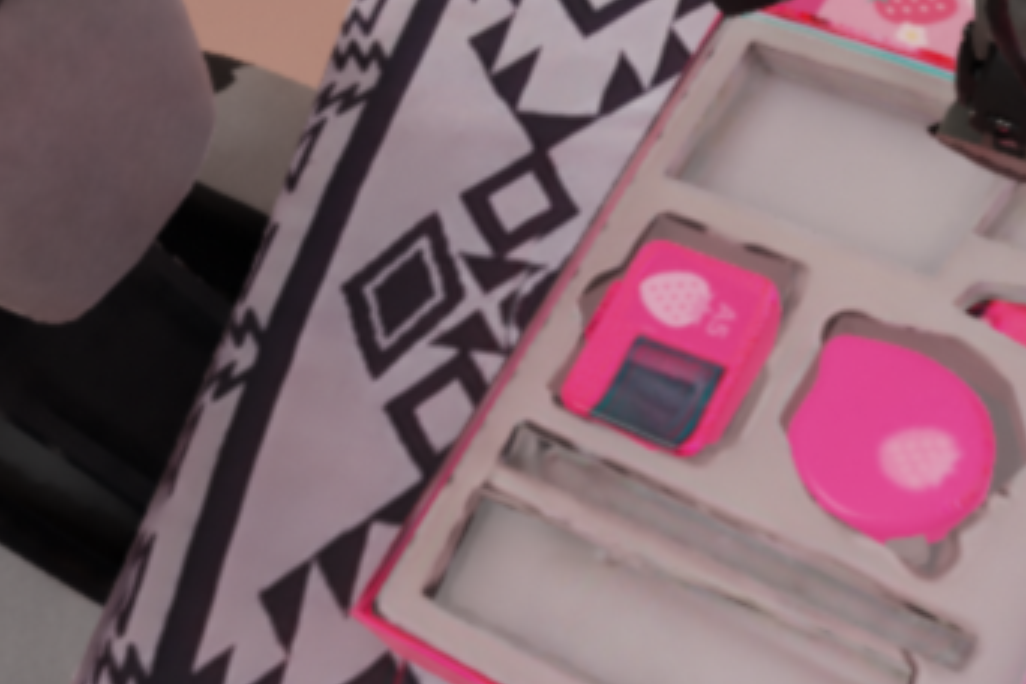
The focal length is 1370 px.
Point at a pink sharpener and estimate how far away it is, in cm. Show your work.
Pixel: (652, 334)
Opposite edges: (631, 437), (716, 259)
Span in the image = √((716 - 631)² + (437 - 259)²) = 197 px
Physical span ≈ 8.3 cm
Distance from the camera = focal length · physical span / span in the image = 1370 · 8.3 / 197 = 57.7 cm
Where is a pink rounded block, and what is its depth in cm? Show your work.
Pixel: (871, 457)
Opposite edges: (846, 521), (939, 366)
Span in the image = √((939 - 846)² + (521 - 366)²) = 181 px
Physical span ≈ 7.1 cm
Distance from the camera = focal length · physical span / span in the image = 1370 · 7.1 / 181 = 53.7 cm
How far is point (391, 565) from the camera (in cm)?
51.8
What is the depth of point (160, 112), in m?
0.623
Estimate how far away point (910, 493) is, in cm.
50.1
